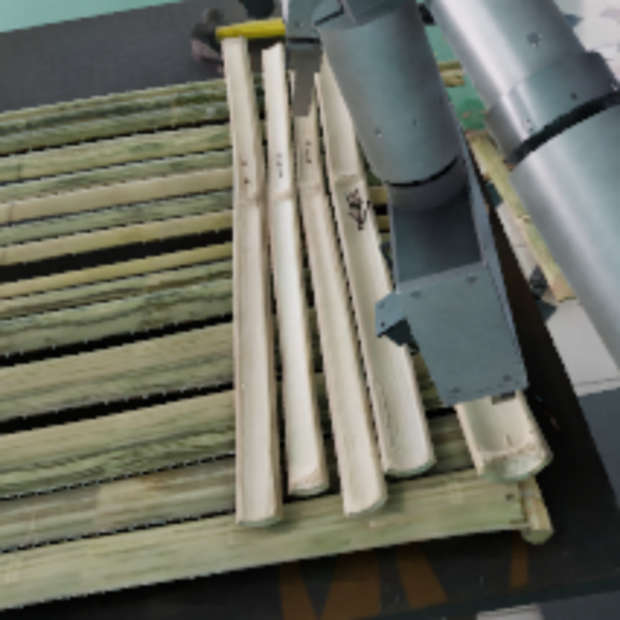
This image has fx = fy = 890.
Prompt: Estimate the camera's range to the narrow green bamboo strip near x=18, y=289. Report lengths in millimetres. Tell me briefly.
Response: Around 760 mm.

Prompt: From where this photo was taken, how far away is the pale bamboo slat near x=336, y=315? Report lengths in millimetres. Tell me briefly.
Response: Close to 661 mm.

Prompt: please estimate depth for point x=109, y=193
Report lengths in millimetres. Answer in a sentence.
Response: Point x=109, y=193 sits about 832 mm away.

